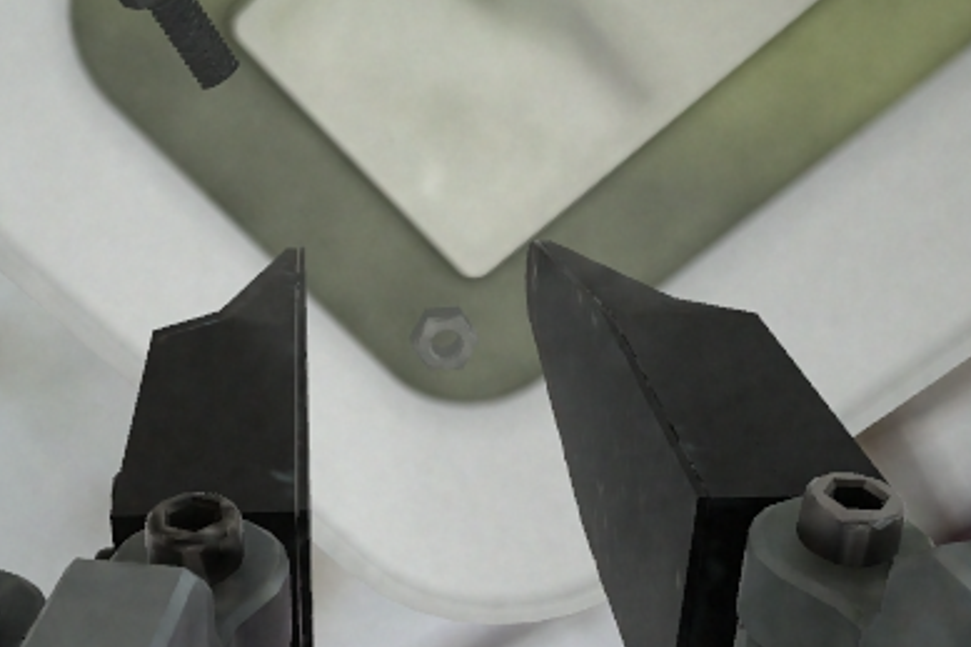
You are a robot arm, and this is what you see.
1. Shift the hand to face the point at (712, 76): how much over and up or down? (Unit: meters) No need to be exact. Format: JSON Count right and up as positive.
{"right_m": 0.05, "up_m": 0.00}
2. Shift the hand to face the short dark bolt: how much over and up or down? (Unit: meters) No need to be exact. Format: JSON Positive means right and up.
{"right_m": -0.03, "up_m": 0.01}
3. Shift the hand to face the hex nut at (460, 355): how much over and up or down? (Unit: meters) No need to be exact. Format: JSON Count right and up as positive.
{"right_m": 0.01, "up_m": -0.04}
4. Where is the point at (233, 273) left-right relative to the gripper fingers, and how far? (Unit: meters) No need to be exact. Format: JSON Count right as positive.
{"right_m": -0.02}
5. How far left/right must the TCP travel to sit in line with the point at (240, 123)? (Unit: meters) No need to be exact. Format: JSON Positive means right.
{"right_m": -0.02}
